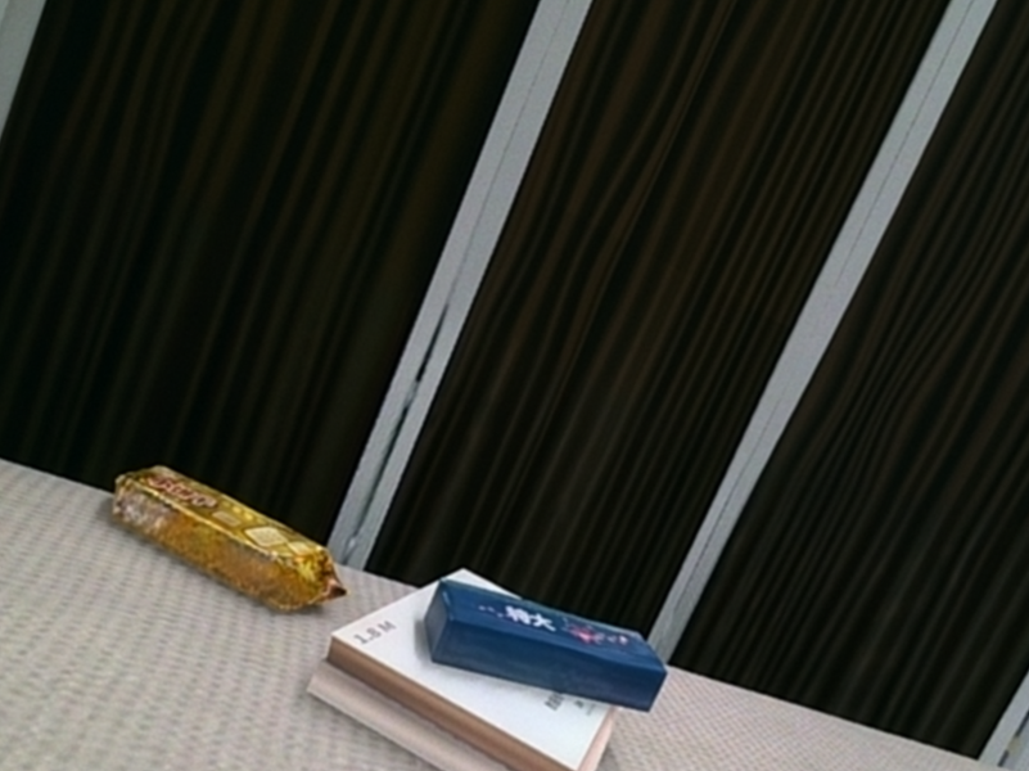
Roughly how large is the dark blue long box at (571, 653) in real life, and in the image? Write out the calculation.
Physical size ≈ 17.0 cm
Edges: (424, 616), (665, 677)
Size in pixels = sqrt((665 - 424)^2 + (677 - 616)^2) = 249 px
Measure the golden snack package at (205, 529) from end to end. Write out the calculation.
Physical size ≈ 18.1 cm
Edges: (115, 482), (337, 597)
Size in pixels = sqrt((337 - 115)^2 + (597 - 482)^2) = 250 px
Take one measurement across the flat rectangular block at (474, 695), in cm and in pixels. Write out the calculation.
Physical size ≈ 17.5 cm
Edges: (351, 623), (596, 767)
Size in pixels = sqrt((596 - 351)^2 + (767 - 623)^2) = 284 px
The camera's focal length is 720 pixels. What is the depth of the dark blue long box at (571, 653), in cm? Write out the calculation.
Depth = focal length * physical size / size in pixels = 720 * 17.0 / 249 = 49.2 cm
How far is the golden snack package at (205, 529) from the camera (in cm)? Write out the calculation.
Depth = focal length * physical size / size in pixels = 720 * 18.1 / 250 = 52.1 cm
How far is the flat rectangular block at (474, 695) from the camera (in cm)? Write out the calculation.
Depth = focal length * physical size / size in pixels = 720 * 17.5 / 284 = 44.4 cm
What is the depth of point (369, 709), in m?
0.430
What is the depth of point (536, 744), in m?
0.410
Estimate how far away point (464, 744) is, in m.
0.416
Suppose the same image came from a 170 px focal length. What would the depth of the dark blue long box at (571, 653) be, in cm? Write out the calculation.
Depth = focal length * physical size / size in pixels = 170 * 17.0 / 249 = 11.6 cm
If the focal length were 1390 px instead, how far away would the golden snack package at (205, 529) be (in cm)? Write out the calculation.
Depth = focal length * physical size / size in pixels = 1390 * 18.1 / 250 = 100.6 cm
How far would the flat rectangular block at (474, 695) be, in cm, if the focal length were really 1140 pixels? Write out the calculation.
Depth = focal length * physical size / size in pixels = 1140 * 17.5 / 284 = 70.2 cm
